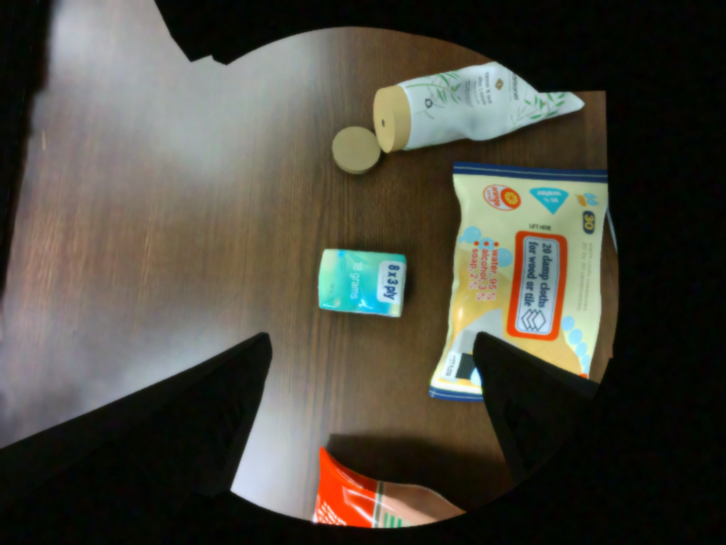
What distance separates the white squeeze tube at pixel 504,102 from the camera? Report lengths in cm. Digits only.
20.5

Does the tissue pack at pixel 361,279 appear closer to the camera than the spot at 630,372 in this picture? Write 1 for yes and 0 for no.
0

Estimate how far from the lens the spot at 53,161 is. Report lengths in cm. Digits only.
23.3

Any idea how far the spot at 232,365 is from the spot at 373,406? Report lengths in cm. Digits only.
16.9

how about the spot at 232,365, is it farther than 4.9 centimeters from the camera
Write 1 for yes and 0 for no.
1

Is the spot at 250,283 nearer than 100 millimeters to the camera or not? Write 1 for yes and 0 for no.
0

